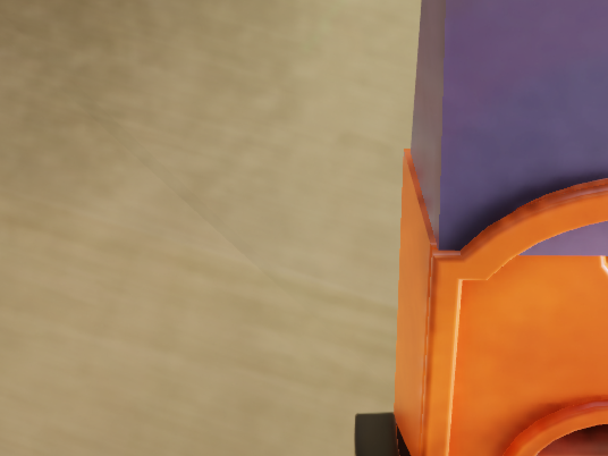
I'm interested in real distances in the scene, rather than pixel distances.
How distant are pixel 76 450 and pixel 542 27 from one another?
0.261 metres

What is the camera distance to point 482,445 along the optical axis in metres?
0.144

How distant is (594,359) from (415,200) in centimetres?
2.5

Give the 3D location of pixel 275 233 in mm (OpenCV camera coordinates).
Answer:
(-7, 1, 341)

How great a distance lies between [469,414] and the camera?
0.463 feet

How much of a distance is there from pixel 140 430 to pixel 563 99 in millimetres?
248

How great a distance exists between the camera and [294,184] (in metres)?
0.340

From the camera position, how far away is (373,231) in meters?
0.337

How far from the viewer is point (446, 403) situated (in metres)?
0.138

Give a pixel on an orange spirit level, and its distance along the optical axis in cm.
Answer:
(597, 261), 12.7 cm

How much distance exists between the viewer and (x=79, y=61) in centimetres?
34.6

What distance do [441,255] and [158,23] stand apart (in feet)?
0.756

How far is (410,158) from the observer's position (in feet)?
0.448

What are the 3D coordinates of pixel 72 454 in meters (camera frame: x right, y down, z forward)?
(-0.061, 0.060, 0.350)

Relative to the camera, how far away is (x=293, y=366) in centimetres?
34.1
